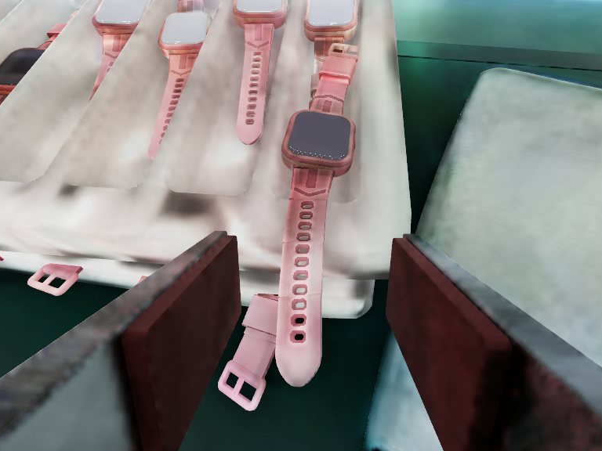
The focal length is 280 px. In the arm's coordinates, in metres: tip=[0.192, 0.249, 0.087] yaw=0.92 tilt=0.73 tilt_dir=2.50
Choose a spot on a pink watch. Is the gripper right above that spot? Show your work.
Pink watch: at (316, 144)
Where the gripper would land: (313, 305)
Gap right in the image: about 0.000 m
Gap up in the image: about 0.096 m
Image right, in the arm's axes = (cos(yaw), sin(yaw)) = (cos(0.92), sin(0.92)) = (0.606, 0.796)
Image up, in the arm's axes = (-sin(yaw), cos(yaw)) = (-0.796, 0.606)
Move = gap right * image right + gap up * image up = 0.000 * (0.606, 0.796) + 0.096 * (-0.796, 0.606) = (-0.076, 0.058) m
Target = tip + move = (0.192, 0.249) + (-0.076, 0.058) = (0.116, 0.307) m
Distance to move = sqrt((-0.076)^2 + 0.058^2) = 0.096 m
Lined up (within 0.02 m)? 0.096 >= 0.02, so no
